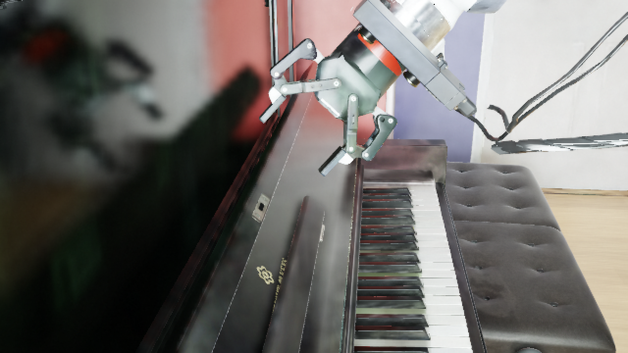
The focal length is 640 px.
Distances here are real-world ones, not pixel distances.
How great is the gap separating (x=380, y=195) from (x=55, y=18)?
0.868m

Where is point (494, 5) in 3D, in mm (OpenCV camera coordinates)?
(171, -163, 606)

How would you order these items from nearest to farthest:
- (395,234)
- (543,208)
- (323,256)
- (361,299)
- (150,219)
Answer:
(150,219), (323,256), (361,299), (395,234), (543,208)

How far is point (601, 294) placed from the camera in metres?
2.280

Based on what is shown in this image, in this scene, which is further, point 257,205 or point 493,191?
point 493,191

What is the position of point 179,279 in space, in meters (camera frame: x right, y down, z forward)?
(-0.131, 0.100, 0.618)

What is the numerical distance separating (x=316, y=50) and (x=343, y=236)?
0.961ft

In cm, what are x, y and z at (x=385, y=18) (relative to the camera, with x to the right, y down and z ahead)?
(6.8, -15.1, 60.7)

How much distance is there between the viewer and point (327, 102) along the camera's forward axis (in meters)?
0.711

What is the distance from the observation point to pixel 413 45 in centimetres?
61.5

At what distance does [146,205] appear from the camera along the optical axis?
20.90 inches

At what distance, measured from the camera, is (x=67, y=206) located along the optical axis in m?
0.393

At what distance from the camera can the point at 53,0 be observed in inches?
14.58

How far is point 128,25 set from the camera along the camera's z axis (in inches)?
18.97

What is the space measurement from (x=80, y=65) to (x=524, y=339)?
1.095 metres

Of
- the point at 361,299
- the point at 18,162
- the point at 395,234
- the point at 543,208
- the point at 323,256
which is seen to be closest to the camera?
the point at 18,162

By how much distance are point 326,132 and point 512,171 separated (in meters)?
1.098

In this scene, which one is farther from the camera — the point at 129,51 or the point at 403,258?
the point at 403,258

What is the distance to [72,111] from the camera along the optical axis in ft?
1.301

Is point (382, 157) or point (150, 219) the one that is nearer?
point (150, 219)

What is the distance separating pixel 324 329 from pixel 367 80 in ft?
0.892

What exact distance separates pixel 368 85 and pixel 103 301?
1.260ft

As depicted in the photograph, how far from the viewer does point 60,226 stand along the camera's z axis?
0.385 metres
